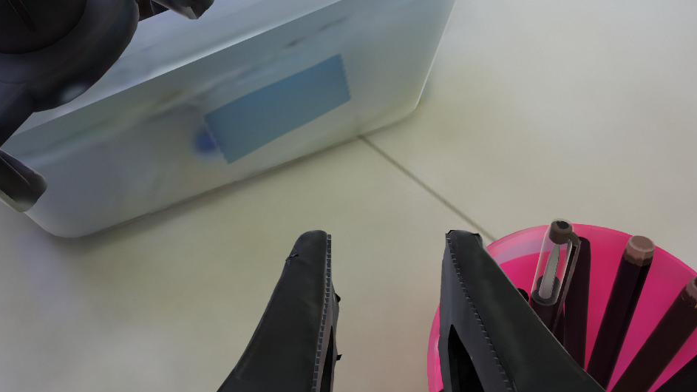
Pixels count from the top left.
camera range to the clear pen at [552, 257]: 24.9 centimeters
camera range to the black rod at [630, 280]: 25.0 centimeters
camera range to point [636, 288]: 25.2 centimeters
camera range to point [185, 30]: 25.0 centimeters
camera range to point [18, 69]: 14.5 centimeters
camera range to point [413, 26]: 35.2 centimeters
